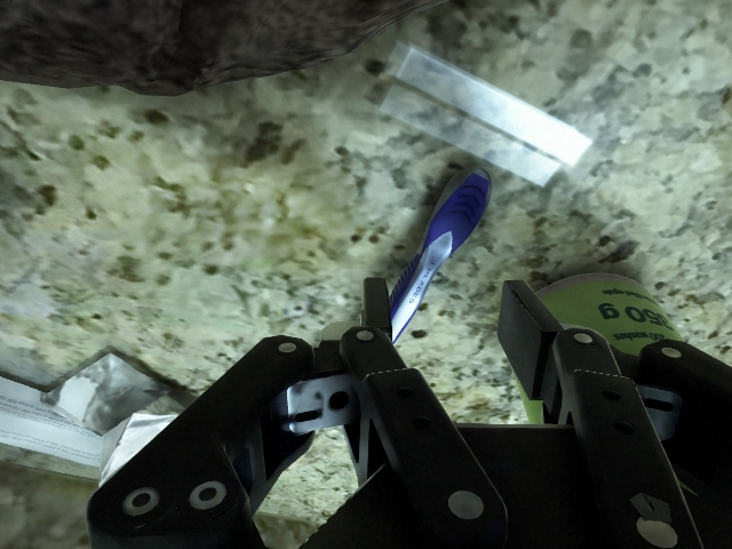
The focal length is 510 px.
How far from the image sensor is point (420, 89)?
0.165 meters

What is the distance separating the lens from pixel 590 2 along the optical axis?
0.495 feet

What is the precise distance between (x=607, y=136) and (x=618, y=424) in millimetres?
125

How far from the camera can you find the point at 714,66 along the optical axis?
0.539ft

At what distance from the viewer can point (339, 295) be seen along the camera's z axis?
0.725 ft

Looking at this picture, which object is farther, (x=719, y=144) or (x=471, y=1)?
(x=719, y=144)

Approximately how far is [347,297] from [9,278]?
0.141 m

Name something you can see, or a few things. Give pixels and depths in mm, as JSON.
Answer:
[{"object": "razor", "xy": [476, 184], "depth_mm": 180}]

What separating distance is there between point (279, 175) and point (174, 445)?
11.6 cm

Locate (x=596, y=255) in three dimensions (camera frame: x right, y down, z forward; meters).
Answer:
(0.095, -0.008, 0.212)

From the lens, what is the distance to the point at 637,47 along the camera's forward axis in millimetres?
159

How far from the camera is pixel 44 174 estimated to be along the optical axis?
0.589 feet

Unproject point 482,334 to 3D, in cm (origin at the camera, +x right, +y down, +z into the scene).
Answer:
(5.4, 2.8, 23.9)

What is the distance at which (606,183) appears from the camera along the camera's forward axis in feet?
0.624

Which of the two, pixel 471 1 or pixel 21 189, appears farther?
pixel 21 189

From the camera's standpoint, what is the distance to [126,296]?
0.217m

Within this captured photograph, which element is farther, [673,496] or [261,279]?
[261,279]

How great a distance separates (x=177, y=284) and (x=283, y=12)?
0.140m
